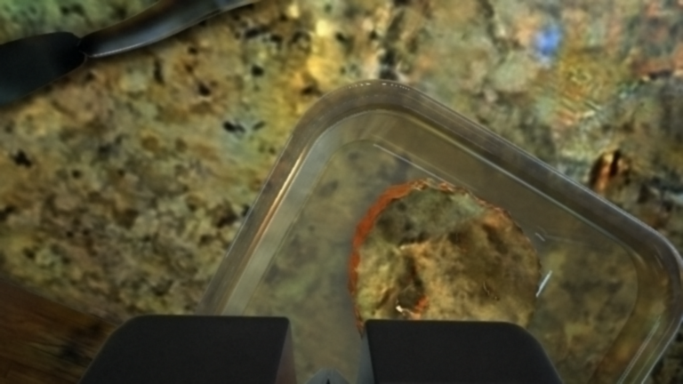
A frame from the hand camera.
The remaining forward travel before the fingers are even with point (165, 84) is 0.08 meters.
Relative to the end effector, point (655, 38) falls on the right.
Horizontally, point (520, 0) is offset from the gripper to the right.
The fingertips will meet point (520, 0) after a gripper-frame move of 0.09 meters to the right, 0.12 meters up and 0.10 meters forward.
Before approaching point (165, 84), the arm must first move 0.07 meters to the left and 0.09 meters up.
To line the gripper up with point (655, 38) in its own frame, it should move 0.15 meters to the right and 0.10 meters up.
